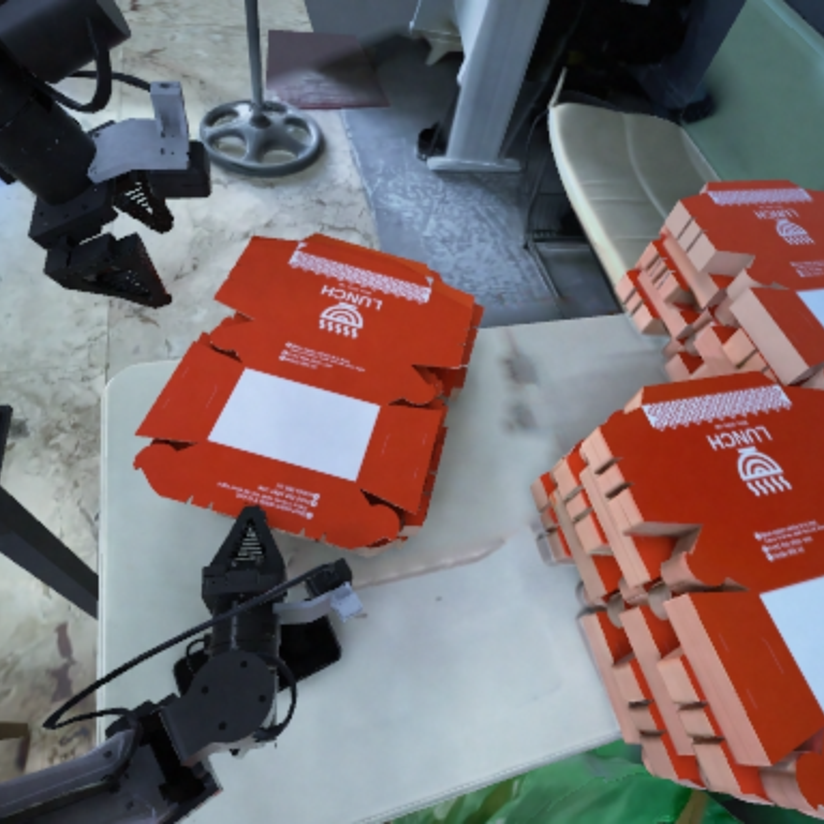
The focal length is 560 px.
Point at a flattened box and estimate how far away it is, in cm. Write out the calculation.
Pixel: (292, 451)
Edge pixels: (184, 354), (437, 427)
Size in pixels = √((437 - 184)² + (427 - 354)²) = 263 px
Actual size ≈ 30.2 cm
Distance from the camera = focal length · actual size / size in pixels = 560 · 30.2 / 263 = 64.3 cm
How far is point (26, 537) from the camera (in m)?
0.77
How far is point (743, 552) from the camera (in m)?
0.54
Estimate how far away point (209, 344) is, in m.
0.67
